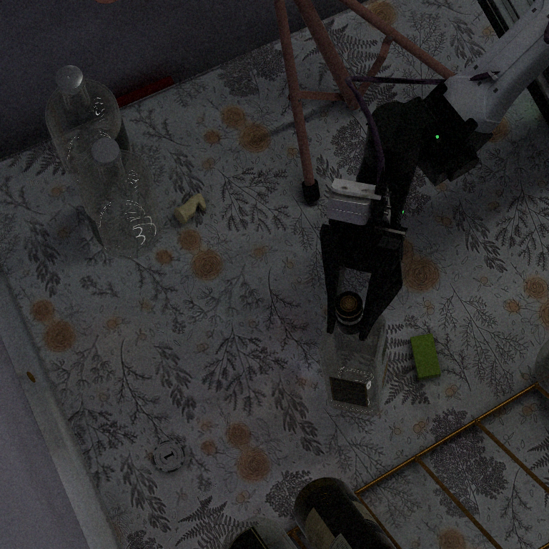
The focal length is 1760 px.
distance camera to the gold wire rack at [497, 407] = 2.1 m
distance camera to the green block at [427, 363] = 2.1 m
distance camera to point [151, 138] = 2.3 m
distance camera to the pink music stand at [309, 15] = 2.1 m
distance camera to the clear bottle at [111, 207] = 2.1 m
